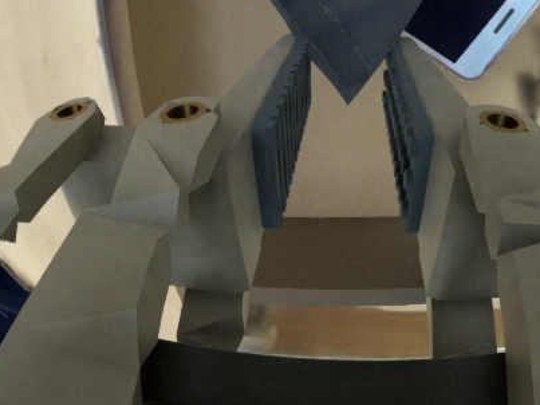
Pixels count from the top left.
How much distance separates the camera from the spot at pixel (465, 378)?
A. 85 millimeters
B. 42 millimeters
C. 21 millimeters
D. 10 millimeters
C.
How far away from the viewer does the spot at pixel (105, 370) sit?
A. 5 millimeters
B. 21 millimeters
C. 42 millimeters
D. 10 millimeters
B.
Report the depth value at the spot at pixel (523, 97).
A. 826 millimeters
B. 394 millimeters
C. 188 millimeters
C.
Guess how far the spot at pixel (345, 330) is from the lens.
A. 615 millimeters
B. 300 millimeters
B.
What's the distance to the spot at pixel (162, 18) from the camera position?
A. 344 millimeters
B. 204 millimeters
B.
